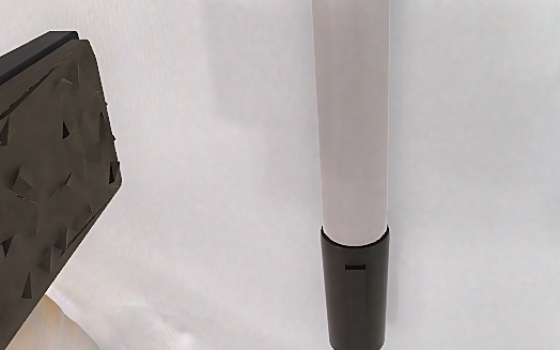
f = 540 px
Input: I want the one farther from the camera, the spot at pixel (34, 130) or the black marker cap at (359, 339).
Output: the black marker cap at (359, 339)
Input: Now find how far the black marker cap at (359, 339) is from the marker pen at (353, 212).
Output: approximately 3.4 cm
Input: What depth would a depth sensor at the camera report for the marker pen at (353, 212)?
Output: approximately 11.4 cm
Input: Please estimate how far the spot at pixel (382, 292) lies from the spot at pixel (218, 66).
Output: approximately 6.4 cm
